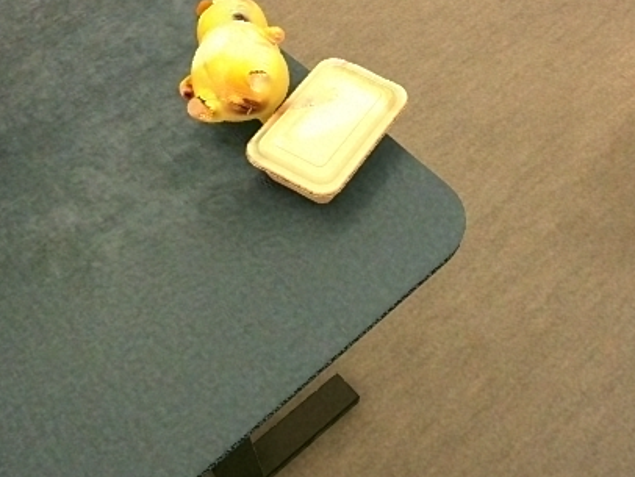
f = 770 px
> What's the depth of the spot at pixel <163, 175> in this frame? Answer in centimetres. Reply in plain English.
I'd say 96.1 centimetres.
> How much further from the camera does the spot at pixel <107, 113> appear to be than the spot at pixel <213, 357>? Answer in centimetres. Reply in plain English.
The spot at pixel <107, 113> is 19.3 centimetres farther back.
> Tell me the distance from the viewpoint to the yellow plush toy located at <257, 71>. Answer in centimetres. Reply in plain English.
It's 90.1 centimetres away.
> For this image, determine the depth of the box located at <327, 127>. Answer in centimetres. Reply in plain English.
Roughly 90.9 centimetres from the viewpoint.
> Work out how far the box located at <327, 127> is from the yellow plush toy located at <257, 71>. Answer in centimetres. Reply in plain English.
About 10.6 centimetres.
